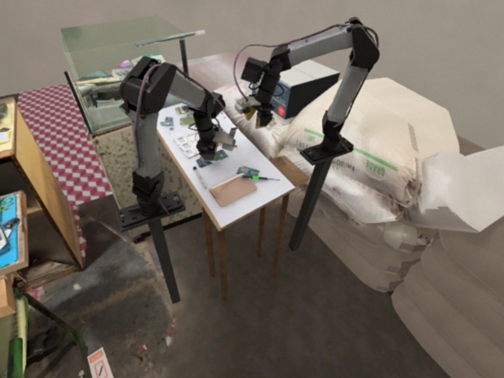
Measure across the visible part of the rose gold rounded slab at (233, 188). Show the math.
True size ≈ 15.3 cm
Opposite edges: (214, 198), (251, 180)
Size in the image = √((251 - 214)² + (198 - 180)²) = 41 px
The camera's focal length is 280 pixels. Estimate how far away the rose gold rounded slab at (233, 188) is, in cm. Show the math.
Distance from the camera = focal length · true size / size in the image = 280 · 15.3 / 41 = 104.5 cm
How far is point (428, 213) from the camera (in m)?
0.942
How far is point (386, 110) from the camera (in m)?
1.094
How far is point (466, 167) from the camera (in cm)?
89.3
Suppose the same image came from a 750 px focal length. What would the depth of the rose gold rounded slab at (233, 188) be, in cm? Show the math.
Distance from the camera = focal length · true size / size in the image = 750 · 15.3 / 41 = 279.9 cm
